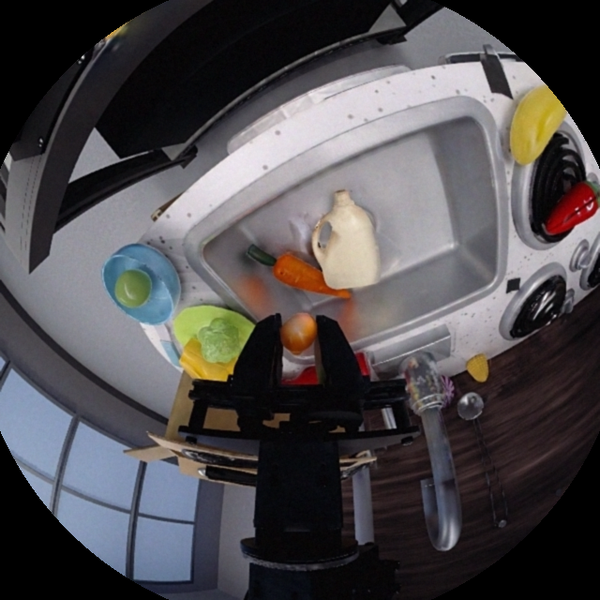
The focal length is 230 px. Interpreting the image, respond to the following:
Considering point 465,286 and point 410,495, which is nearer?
point 465,286

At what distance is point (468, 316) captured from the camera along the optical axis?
0.667 feet

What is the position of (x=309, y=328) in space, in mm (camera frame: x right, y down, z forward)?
(5, 13, 106)

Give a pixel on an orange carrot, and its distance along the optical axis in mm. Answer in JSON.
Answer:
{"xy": [309, 277], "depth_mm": 224}

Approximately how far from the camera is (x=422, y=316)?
0.655ft

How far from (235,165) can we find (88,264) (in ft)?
4.093

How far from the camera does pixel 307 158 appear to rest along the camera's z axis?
11.3 centimetres

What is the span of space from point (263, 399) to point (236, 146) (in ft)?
0.853

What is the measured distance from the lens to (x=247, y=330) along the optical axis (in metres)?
0.206

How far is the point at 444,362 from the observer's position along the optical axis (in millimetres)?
265

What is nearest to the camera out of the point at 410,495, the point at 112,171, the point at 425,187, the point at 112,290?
the point at 112,290

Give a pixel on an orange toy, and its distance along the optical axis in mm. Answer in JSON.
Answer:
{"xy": [302, 336], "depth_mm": 105}

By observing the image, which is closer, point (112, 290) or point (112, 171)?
point (112, 290)

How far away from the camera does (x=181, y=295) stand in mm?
188

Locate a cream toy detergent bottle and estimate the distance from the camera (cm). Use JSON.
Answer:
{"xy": [354, 242], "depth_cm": 18.8}

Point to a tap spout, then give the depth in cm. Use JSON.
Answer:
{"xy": [444, 487], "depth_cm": 11.6}

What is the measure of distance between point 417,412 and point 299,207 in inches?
9.15

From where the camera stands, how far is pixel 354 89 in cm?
8.4

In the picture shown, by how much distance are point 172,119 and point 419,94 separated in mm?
332

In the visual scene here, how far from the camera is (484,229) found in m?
0.150

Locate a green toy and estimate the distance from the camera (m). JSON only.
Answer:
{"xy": [132, 286], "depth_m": 0.142}

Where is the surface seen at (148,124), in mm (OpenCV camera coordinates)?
(-197, -229, 182)
